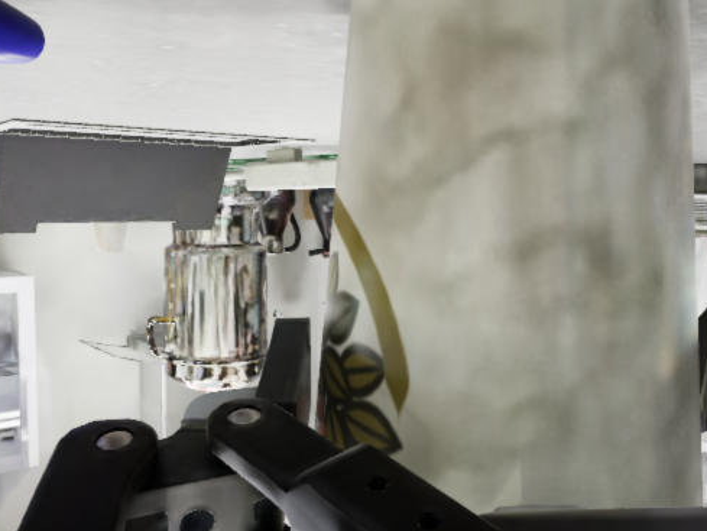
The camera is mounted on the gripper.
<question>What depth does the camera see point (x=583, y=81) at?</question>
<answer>0.120 metres</answer>
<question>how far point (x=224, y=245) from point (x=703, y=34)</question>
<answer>1.355 metres</answer>
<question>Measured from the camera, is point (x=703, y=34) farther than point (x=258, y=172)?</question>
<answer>no</answer>
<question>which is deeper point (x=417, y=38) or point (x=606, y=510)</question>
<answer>point (x=417, y=38)</answer>
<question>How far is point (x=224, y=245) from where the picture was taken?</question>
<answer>1.511 metres</answer>
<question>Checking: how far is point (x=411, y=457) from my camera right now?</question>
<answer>0.128 metres</answer>
